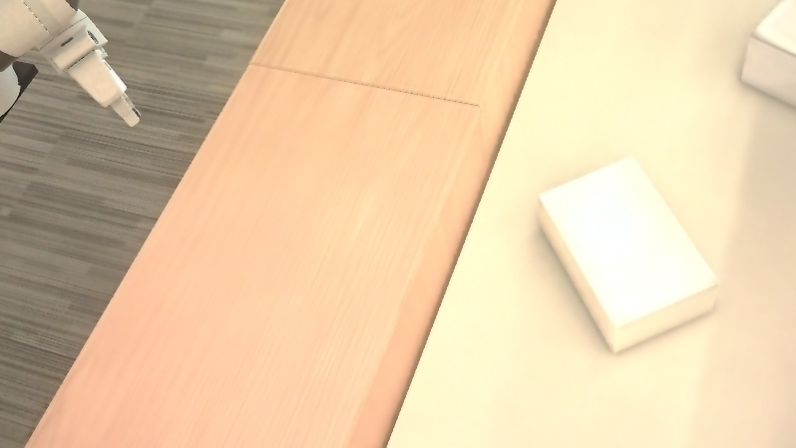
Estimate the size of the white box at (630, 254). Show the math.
True size ≈ 26.1 cm
Endpoints: (585, 175), (672, 328)
Size in the image = √((672 - 585)² + (328 - 175)²) = 176 px
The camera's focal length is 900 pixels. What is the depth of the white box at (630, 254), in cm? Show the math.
Distance = focal length · true size / size in the image = 900 · 26.1 / 176 = 133.5 cm
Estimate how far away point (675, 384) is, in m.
1.263
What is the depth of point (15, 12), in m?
1.218
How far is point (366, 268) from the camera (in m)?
1.263
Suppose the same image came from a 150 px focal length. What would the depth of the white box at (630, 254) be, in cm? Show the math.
Distance = focal length · true size / size in the image = 150 · 26.1 / 176 = 22.2 cm
